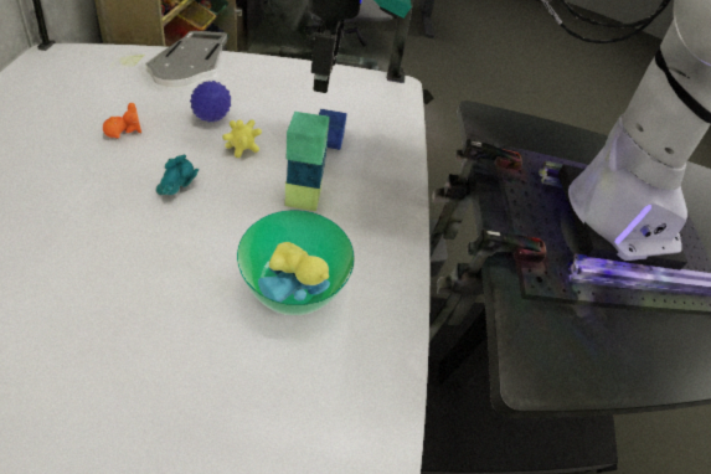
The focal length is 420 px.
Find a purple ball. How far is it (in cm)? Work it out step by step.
Position in the image: (216, 98)
Edge pixels: (210, 80), (210, 121)
Apparent size = 121 - 80 = 41 px
True size ≈ 8.2 cm
Depth = focal length * true size / apparent size = 420 * 8.2 / 41 = 84.0 cm
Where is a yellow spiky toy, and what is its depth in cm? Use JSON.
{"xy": [246, 137], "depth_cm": 76.1}
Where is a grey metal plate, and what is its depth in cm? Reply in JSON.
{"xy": [187, 56], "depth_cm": 101.6}
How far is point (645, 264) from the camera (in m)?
0.47
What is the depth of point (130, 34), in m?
1.46
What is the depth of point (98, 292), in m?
0.57
